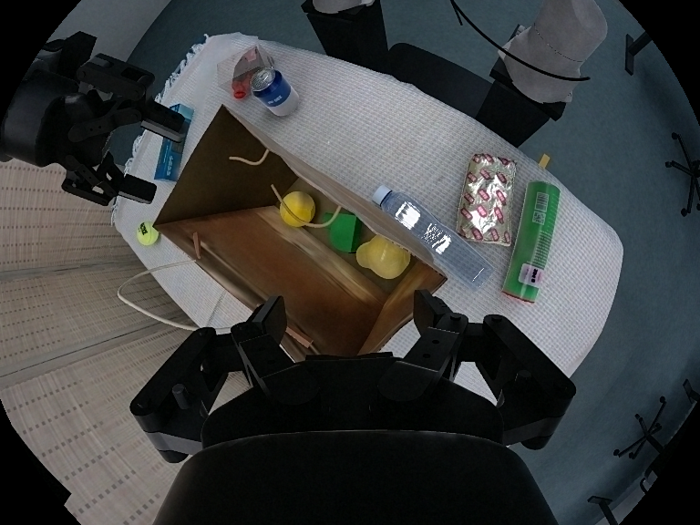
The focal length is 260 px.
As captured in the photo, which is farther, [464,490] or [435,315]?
[435,315]

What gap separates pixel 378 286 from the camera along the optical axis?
18.35 inches

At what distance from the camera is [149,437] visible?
0.050 meters

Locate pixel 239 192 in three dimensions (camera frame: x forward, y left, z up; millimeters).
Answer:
(349, 164, 103)

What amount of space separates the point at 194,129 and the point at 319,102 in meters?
0.357

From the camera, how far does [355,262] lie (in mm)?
472

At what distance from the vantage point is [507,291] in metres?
0.377

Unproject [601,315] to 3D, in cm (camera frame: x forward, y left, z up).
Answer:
(36.6, -54.7, -11.6)

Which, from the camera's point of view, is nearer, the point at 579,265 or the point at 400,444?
the point at 400,444

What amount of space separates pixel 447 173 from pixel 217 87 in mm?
615

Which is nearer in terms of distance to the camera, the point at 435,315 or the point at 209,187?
the point at 435,315

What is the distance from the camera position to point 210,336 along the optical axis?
0.096 m

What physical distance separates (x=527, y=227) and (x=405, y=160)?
245 mm

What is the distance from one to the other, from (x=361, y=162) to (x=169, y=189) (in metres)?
0.527

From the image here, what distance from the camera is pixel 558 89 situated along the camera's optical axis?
296 mm

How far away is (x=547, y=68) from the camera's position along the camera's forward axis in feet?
0.859

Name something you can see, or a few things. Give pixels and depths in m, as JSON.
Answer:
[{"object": "green chips tube", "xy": [527, 241], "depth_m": 0.353}]

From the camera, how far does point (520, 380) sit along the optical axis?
2.43 inches
